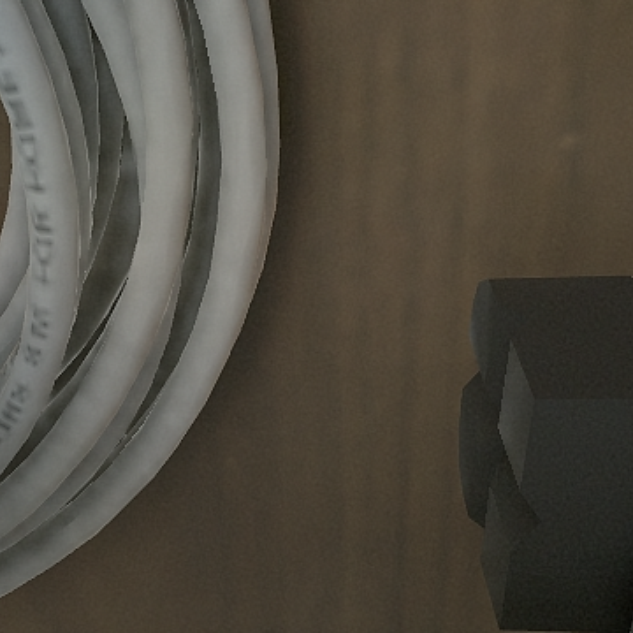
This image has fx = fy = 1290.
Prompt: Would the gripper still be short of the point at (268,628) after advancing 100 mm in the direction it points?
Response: No

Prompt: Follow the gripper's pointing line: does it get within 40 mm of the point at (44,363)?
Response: Yes

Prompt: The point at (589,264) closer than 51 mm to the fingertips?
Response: No

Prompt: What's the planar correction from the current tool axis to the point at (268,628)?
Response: 15 mm right, 87 mm down

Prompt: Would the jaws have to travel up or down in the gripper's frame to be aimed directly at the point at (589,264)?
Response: Down

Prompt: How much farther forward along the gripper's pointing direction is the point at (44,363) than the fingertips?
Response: 31 mm

